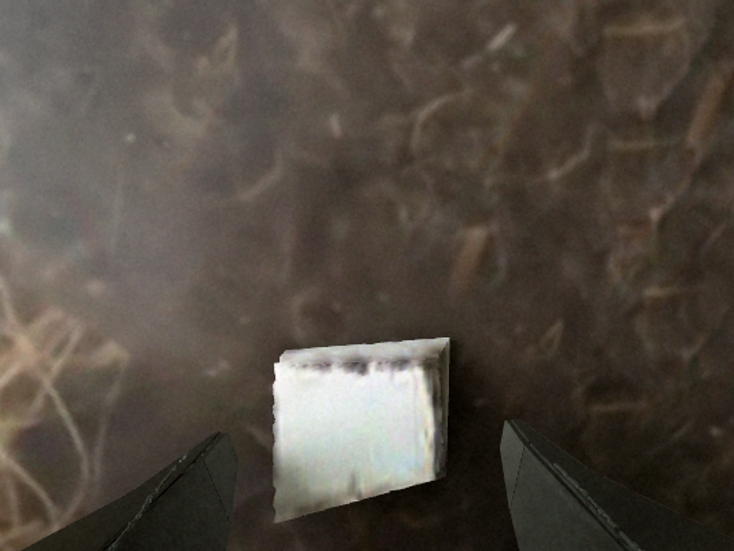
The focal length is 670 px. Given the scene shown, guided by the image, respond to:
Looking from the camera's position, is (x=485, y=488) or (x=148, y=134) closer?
(x=148, y=134)

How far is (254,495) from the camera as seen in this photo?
162 millimetres

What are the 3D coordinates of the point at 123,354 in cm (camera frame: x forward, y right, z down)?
(15.4, -5.6, 1.8)

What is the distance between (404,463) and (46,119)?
4.12 inches

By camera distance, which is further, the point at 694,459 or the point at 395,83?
the point at 694,459

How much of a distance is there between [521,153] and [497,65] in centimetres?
2.0

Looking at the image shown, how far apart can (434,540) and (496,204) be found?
0.279ft

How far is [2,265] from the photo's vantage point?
0.486ft

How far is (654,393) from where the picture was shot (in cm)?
16.4

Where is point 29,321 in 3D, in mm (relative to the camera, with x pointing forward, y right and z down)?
(151, -75, 10)

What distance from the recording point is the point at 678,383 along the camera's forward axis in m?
0.16

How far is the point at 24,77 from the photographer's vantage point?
141mm

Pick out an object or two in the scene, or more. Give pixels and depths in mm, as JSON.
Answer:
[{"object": "white block", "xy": [346, 424], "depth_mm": 141}]

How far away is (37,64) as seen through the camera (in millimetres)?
141

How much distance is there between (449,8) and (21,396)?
129 mm

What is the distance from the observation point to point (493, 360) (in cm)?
15.9

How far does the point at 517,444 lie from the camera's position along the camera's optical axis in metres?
0.13
